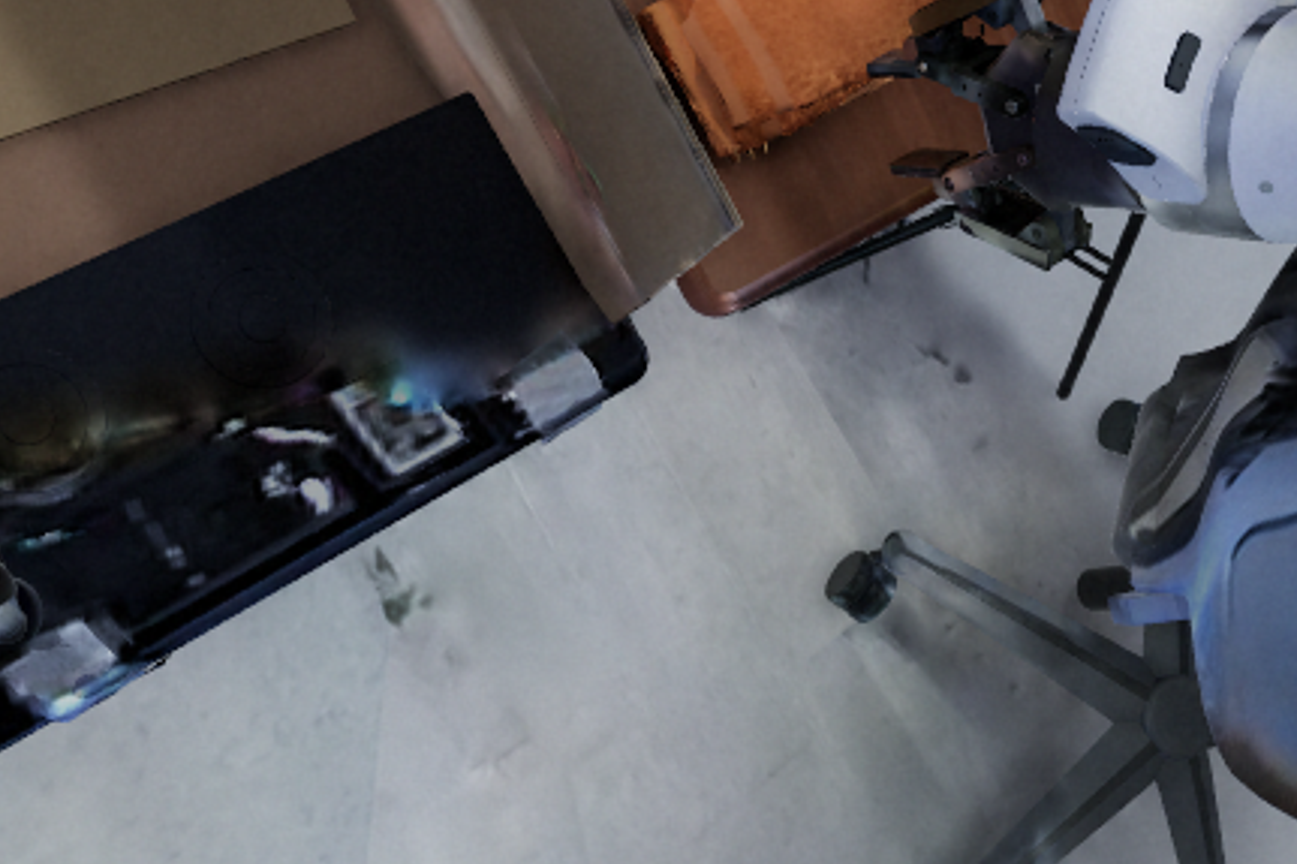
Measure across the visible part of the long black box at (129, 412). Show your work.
Physical size ≈ 17.7 cm
Edges: (56, 274), (235, 613)
Size in pixels = √((235 − 56)² + (613 − 274)²) = 383 px
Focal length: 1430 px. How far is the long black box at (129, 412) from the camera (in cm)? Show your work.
Depth = focal length × physical size / size in pixels = 1430 × 17.7 / 383 = 66.1 cm
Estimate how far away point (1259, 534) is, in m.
1.087
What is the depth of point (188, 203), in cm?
73.5
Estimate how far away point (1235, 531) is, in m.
1.104
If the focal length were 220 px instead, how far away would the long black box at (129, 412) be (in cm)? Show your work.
Depth = focal length × physical size / size in pixels = 220 × 17.7 / 383 = 10.2 cm
